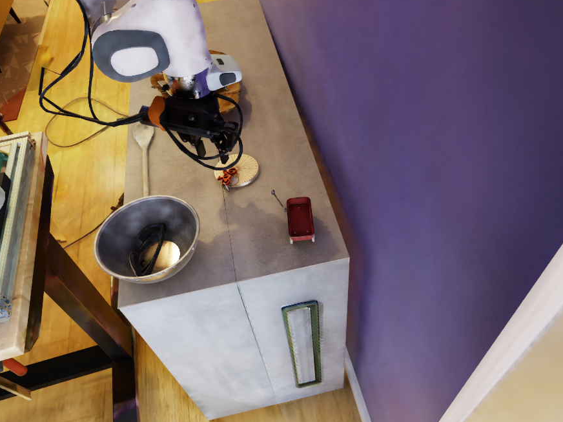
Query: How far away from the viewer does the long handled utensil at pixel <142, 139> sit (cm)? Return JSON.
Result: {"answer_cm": 111.6}
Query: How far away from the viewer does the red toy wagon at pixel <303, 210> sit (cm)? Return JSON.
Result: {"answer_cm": 89.2}
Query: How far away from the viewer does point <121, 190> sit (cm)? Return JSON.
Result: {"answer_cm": 209.3}
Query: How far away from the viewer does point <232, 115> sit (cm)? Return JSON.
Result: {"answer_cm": 115.7}
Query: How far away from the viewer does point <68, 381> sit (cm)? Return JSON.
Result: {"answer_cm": 151.7}
